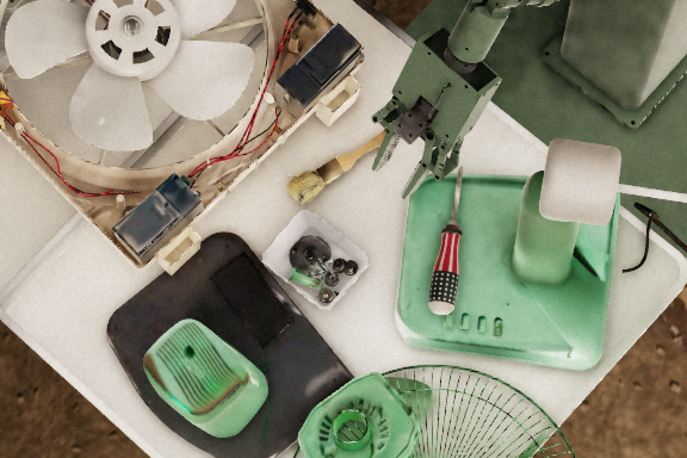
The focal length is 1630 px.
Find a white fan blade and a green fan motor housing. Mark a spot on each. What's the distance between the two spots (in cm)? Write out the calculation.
White fan blade: pixel (59, 25), depth ≈ 190.2 cm
Green fan motor housing: pixel (221, 377), depth ≈ 179.8 cm
Gap in the image plane ≈ 45.2 cm
Depth gap = 190.2 − 179.8 = 10.4 cm
Distance = √(gap in the image plane² + depth gap²) = √(45.2² + 10.4²) = 46.4 cm
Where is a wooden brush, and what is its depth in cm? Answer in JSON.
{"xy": [299, 183], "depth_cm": 198.2}
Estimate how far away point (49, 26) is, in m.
1.898
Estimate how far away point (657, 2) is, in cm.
202.0
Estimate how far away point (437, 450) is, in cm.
191.9
